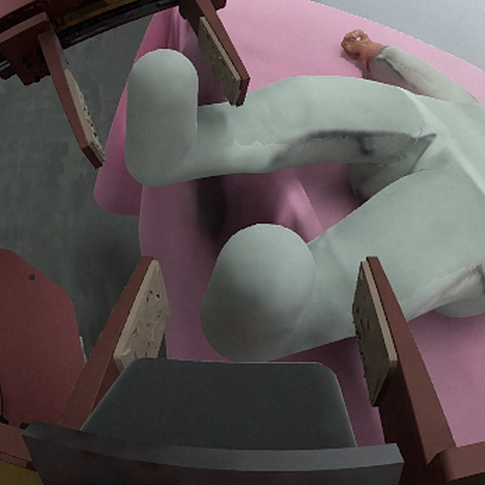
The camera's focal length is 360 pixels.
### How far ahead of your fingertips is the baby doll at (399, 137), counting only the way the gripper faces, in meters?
Around 0.099 m to go.

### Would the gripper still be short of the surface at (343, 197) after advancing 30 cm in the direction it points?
No

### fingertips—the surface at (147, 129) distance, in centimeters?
That's about 7.3 cm.

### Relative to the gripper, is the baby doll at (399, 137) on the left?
No

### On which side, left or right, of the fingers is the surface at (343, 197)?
Right, as far as I can tell.

